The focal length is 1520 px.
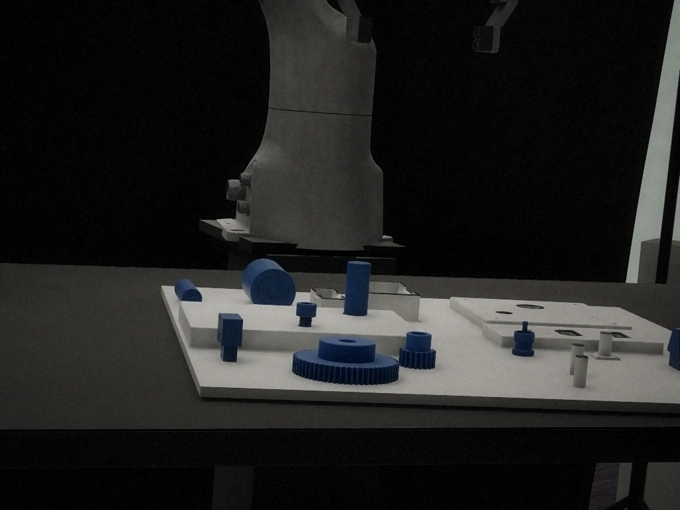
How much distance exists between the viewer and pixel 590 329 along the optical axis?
42.67 inches

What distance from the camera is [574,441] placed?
2.800 feet

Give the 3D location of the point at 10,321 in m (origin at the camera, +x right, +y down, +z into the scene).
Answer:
(-0.224, 0.046, 1.033)

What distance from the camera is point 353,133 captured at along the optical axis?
5.151 ft

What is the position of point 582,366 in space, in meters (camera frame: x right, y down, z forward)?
(0.145, 0.066, 0.904)

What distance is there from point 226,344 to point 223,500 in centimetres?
78.9

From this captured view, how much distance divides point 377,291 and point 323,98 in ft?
1.406

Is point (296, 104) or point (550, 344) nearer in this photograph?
point (550, 344)

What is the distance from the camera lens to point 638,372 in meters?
0.973

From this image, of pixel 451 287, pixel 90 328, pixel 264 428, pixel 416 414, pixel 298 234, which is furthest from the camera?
pixel 298 234

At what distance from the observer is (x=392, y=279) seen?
4.596 ft

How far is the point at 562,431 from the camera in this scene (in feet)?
2.728

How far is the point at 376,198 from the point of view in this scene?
1.616m

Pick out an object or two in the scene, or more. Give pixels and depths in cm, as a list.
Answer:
- larger blue peg (352,306): 103.2 cm
- thick blue cylinder (275,291): 109.9 cm
- small blue gear (417,358): 92.8 cm
- big blue gear (338,360): 87.8 cm

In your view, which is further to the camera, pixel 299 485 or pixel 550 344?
pixel 299 485

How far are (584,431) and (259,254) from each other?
0.765 m

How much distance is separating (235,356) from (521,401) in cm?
17.3

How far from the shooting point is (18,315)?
1062 millimetres
